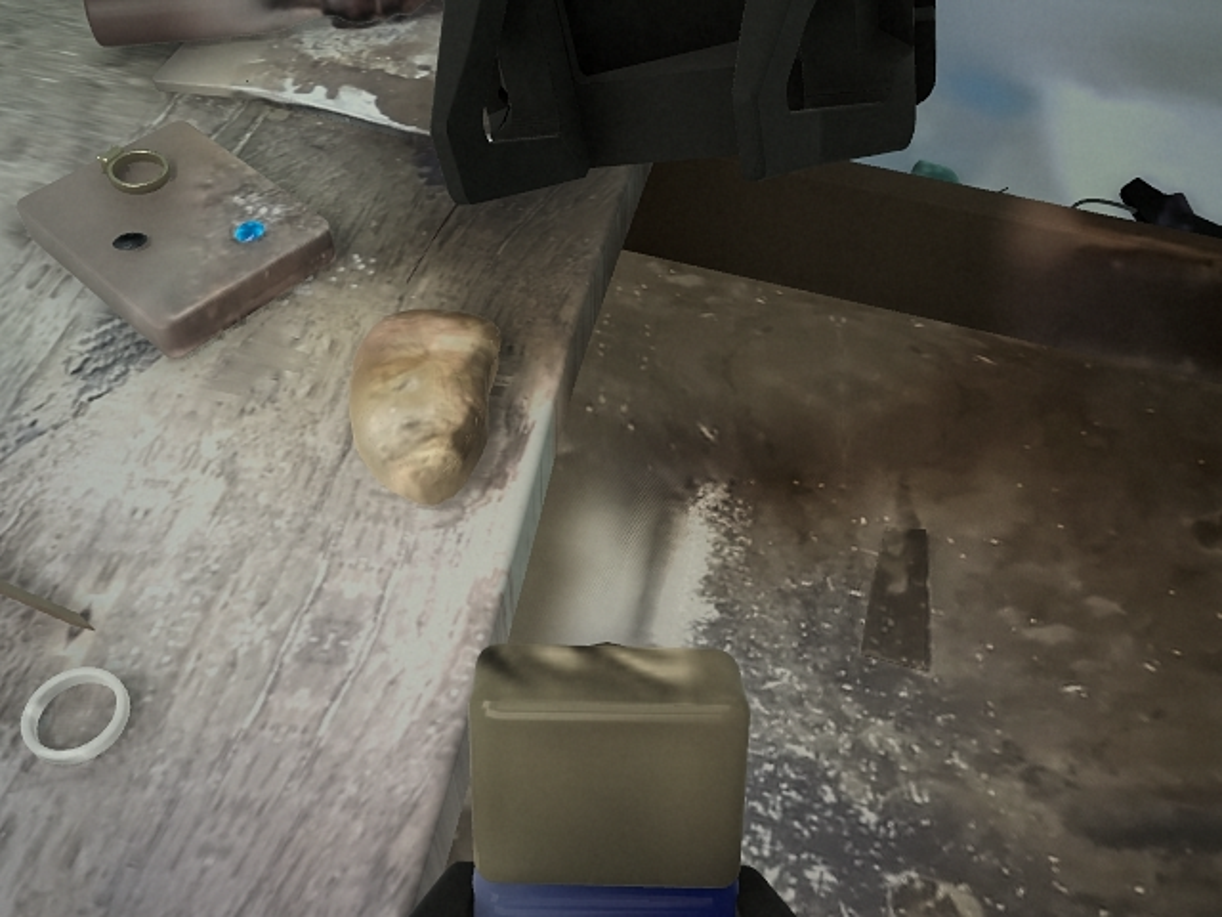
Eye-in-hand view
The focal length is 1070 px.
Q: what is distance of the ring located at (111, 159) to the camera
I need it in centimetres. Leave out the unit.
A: 32.4
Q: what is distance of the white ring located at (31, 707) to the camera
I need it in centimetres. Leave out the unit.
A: 22.8
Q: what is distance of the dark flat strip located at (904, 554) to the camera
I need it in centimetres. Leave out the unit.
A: 38.9
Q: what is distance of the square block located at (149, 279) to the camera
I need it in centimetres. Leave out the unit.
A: 29.9
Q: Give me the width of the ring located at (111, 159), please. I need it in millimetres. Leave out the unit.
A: 21
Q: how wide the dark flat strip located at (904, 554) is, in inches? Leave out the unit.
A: 0.8
